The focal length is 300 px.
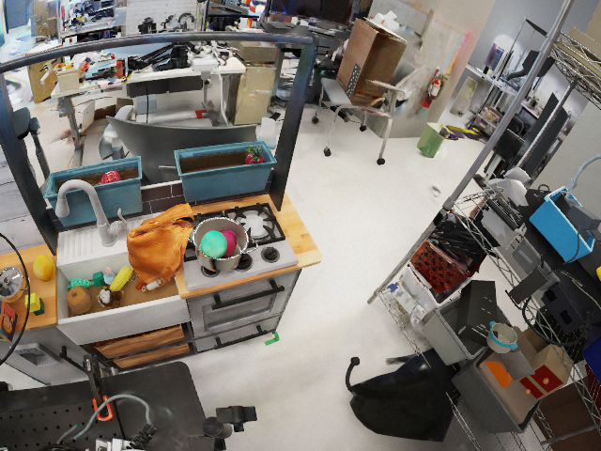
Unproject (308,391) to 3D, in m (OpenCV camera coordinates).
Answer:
(0.032, 0.670, 1.082)

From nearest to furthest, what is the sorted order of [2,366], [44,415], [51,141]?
1. [44,415]
2. [2,366]
3. [51,141]

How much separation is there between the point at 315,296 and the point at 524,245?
0.939 meters

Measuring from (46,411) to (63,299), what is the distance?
0.386 meters

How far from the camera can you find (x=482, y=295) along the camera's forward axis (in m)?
1.100

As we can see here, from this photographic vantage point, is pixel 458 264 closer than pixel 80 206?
No

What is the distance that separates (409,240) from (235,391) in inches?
52.90

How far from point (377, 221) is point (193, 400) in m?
1.615

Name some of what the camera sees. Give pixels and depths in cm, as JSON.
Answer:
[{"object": "green ball", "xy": [217, 247], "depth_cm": 62.7}, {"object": "steel pot", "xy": [214, 225], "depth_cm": 72.2}, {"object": "teal planter", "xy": [236, 178], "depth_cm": 78.0}, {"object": "orange towel", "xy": [158, 241], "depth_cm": 62.1}]

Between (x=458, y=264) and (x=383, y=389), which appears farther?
(x=458, y=264)

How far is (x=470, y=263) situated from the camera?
3.691ft

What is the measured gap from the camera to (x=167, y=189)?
747mm

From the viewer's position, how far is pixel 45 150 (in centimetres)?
159.5

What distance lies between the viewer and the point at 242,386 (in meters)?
1.040

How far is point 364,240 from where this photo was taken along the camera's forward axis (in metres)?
1.712

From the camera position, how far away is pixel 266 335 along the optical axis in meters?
1.208

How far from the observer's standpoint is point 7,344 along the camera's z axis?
1.584 ft

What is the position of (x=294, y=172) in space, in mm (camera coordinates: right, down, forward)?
(-41, -355, 1980)
